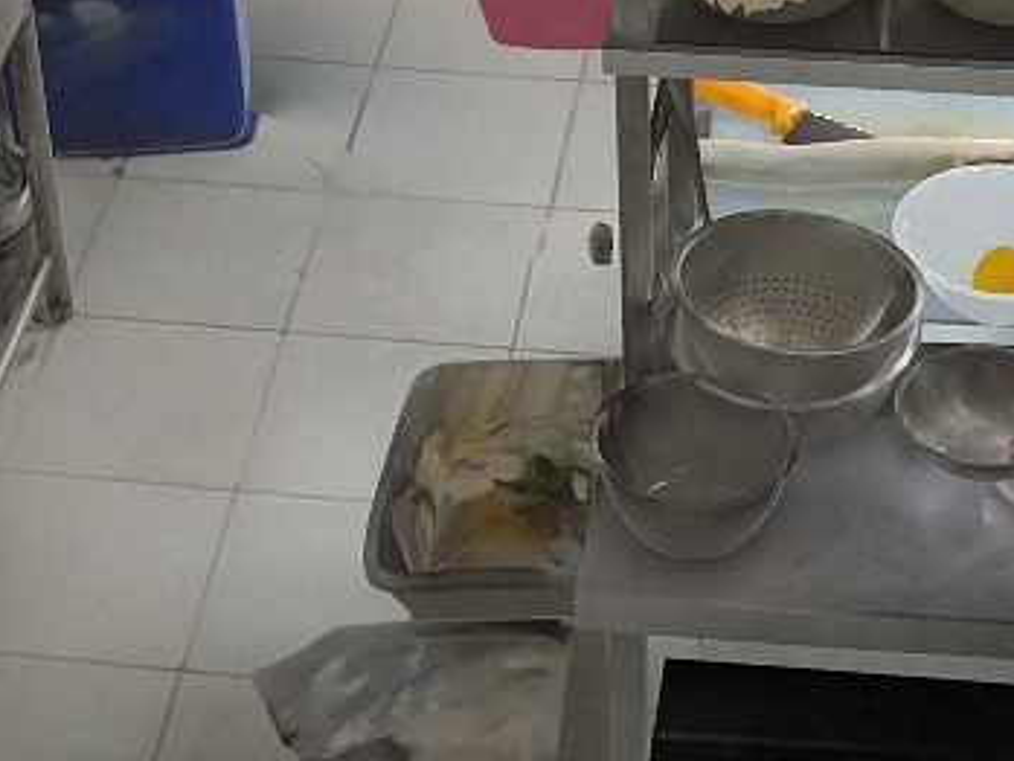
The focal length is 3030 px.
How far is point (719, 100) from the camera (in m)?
2.896
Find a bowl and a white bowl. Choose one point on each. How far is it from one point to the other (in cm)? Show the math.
Bowl: at (722, 480), depth ≈ 252.1 cm
White bowl: at (945, 207), depth ≈ 269.4 cm
Gap across the image ≈ 30.2 cm
Depth gap = 269.4 − 252.1 = 17.3 cm
Straight-line distance = √(gap across the image² + depth gap²) = √(30.2² + 17.3²) = 34.8 cm
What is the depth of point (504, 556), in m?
2.940
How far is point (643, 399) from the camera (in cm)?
250.4
